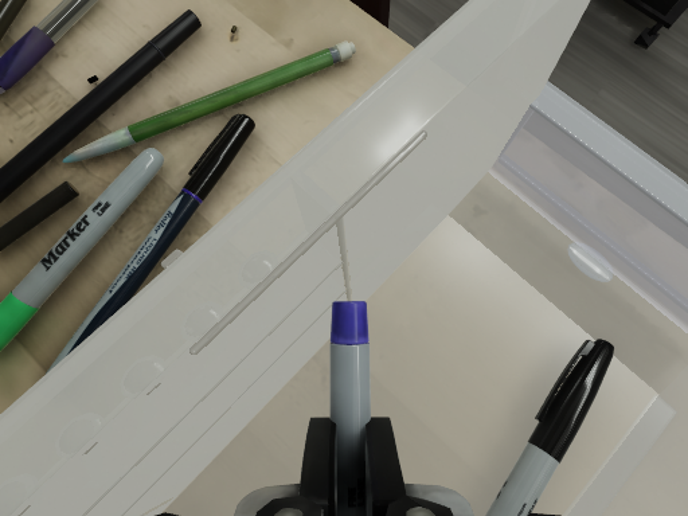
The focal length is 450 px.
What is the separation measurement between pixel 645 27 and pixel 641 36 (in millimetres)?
90

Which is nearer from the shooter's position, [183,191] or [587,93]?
[183,191]

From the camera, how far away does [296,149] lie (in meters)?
0.21

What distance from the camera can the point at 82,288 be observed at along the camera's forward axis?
0.654ft

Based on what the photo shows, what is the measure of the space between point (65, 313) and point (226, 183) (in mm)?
91

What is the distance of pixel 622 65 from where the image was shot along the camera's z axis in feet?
4.28

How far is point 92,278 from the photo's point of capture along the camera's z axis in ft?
0.66

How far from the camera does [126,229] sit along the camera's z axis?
0.21m

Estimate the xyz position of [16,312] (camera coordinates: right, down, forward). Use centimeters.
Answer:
(-13.5, 2.3, 18.5)

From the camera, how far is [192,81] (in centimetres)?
22.6

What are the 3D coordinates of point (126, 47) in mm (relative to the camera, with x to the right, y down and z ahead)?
(-112, -109, 232)

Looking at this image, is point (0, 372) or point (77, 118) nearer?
point (0, 372)

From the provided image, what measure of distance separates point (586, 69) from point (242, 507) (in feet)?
5.05

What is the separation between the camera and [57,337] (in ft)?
0.64

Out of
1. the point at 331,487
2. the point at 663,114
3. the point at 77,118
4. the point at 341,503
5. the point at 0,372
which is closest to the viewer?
the point at 331,487

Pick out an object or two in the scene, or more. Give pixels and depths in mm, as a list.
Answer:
- purple writing instrument (62, 16): 226 mm
- green pen (192, 106): 213 mm
- long black pen (14, 169): 203 mm
- marker (86, 238): 195 mm

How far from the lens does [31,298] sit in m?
0.19

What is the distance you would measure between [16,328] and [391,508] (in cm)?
18.4
